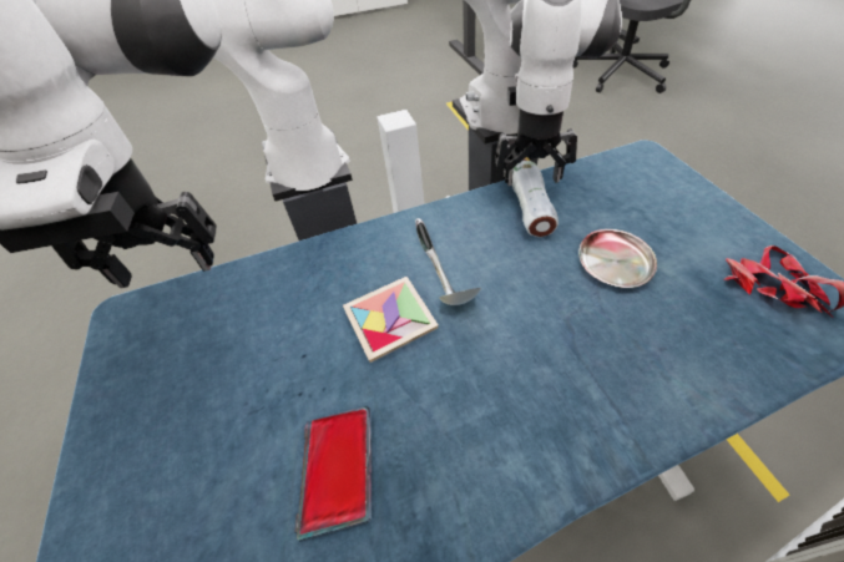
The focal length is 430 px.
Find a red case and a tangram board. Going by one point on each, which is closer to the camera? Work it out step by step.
Red case: at (333, 454), depth ≈ 54.7 cm
Tangram board: at (413, 330), depth ≈ 67.8 cm
Comparison: 54.7 < 67.8
Closer to the camera: red case
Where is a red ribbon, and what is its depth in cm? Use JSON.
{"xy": [792, 298], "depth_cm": 66.5}
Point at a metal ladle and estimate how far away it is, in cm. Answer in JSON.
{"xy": [422, 229], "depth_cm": 82.7}
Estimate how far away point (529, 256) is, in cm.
78.2
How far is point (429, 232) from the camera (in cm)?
83.5
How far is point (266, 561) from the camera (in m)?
0.479
